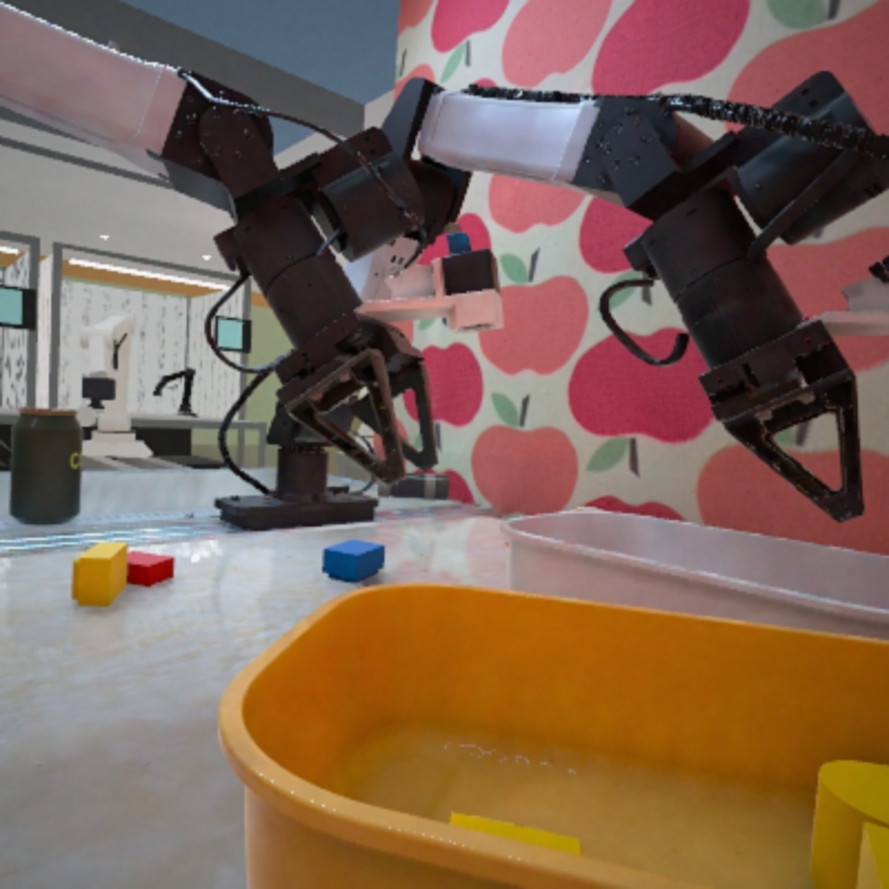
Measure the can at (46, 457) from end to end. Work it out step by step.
Real span ~ 11.6 cm
Edges: (44, 526), (48, 409)
Span in the image = sqrt((48 - 44)**2 + (526 - 409)**2) = 117 px
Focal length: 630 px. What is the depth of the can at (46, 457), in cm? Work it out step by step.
Depth = focal length * real span / span in the image = 630 * 11.6 / 117 = 62.5 cm
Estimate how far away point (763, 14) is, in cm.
64.8
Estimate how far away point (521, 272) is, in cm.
89.9
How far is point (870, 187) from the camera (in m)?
0.335
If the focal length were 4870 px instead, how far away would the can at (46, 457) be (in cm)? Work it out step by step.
Depth = focal length * real span / span in the image = 4870 * 11.6 / 117 = 482.8 cm
